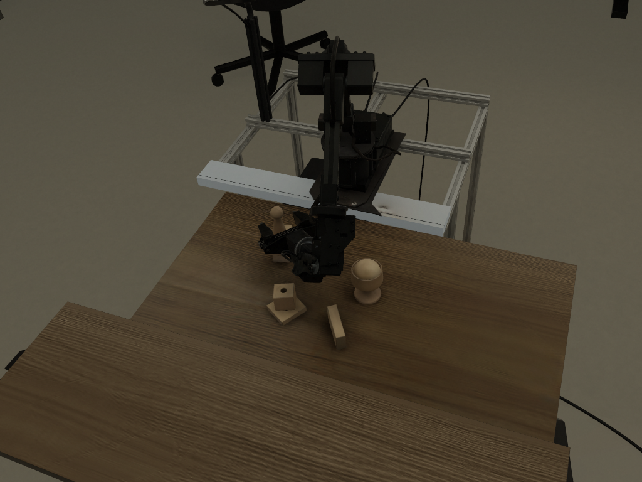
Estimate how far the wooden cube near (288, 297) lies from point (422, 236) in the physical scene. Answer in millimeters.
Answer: approximately 271 millimetres
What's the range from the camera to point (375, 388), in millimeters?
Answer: approximately 830 millimetres
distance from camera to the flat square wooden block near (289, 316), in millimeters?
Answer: approximately 920 millimetres
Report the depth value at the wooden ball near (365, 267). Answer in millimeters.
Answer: approximately 899 millimetres
